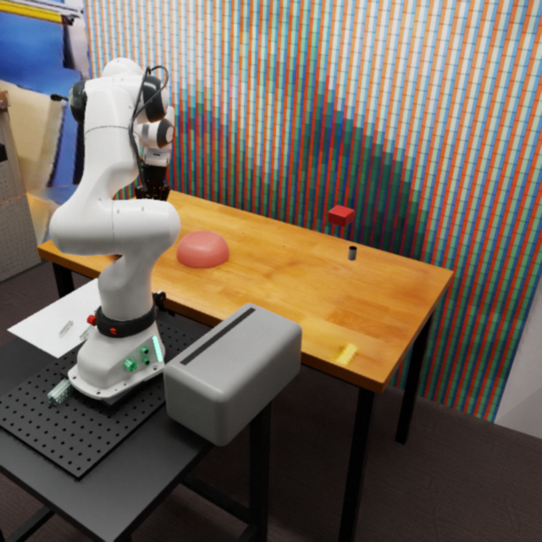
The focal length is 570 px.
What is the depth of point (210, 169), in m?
2.40
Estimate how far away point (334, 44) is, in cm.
192.7
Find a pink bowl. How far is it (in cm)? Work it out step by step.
Position in the image: (210, 246)
Edges: (177, 249), (228, 249)
Size in pixels = 228 - 177 = 51 px
True size ≈ 15.9 cm
Depth = focal length · true size / size in pixels = 570 · 15.9 / 51 = 177.7 cm
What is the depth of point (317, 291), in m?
1.67
